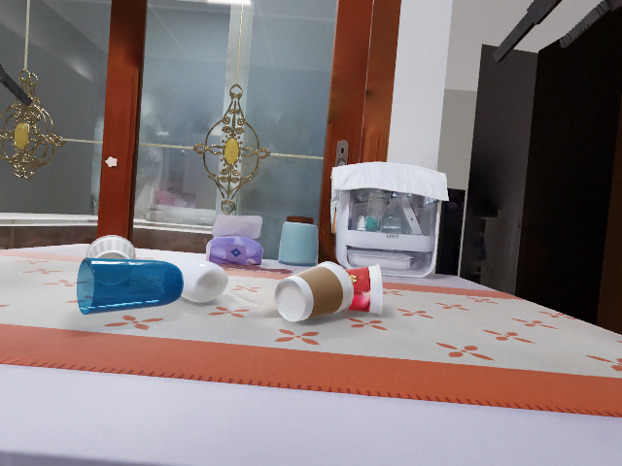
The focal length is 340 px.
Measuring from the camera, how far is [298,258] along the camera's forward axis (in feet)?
3.10

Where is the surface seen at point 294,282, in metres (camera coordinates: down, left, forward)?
(0.061, 0.020, 0.417)

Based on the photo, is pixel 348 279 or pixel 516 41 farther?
pixel 348 279

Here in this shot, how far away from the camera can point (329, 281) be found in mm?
435

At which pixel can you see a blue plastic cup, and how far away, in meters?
[97,292], 0.361 meters

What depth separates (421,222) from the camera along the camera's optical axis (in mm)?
1036

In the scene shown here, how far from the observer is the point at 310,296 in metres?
0.41

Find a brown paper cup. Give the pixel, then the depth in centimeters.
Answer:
(320, 293), 41.6 centimeters

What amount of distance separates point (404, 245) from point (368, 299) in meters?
0.45

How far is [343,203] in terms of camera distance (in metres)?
0.91

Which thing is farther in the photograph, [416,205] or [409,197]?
[416,205]

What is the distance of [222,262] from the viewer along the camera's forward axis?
2.807 feet

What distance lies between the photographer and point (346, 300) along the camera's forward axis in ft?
1.48

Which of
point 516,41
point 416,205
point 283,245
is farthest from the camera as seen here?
point 416,205

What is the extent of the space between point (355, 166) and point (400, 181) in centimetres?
12.9

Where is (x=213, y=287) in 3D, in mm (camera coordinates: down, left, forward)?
(75, 134, 466)

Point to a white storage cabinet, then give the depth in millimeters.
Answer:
(366, 195), 1050 millimeters

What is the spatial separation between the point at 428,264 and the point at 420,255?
104mm

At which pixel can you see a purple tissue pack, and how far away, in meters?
(227, 227), 0.883 meters

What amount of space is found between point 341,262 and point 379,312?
17.16 inches

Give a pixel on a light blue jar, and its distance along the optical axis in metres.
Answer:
(295, 249), 0.946 metres

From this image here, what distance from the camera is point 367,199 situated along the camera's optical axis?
1.05m
